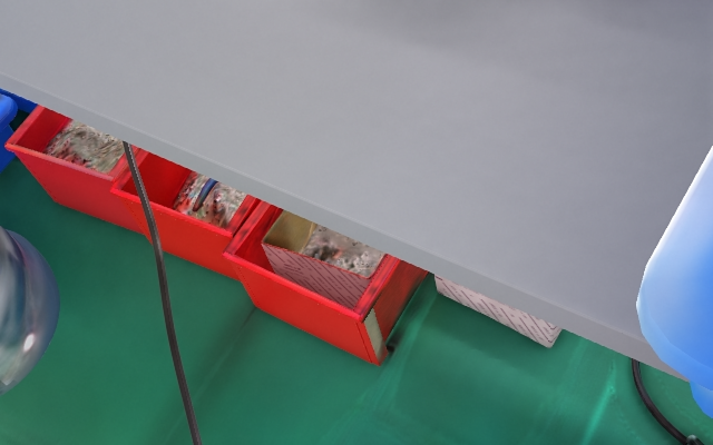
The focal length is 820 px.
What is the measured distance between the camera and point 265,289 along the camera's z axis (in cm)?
80.7

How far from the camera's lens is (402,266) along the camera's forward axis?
79.2 centimetres

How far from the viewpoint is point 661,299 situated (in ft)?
0.69

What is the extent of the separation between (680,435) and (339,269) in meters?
0.34

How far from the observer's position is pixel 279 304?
82.2 centimetres

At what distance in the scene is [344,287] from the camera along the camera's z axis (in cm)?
78.7

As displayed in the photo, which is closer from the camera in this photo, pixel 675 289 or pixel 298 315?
pixel 675 289

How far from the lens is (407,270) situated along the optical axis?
80.9cm

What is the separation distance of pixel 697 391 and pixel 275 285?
551 millimetres

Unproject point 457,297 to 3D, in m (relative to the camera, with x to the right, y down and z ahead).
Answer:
(0.103, 0.077, 0.832)

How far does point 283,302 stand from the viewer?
2.652ft

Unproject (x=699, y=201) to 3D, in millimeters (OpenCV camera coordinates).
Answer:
(94, -6, 225)

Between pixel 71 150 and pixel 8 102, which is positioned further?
pixel 8 102

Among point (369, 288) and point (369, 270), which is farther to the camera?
point (369, 270)

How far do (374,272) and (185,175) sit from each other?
301 millimetres

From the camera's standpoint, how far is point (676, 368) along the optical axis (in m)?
0.21
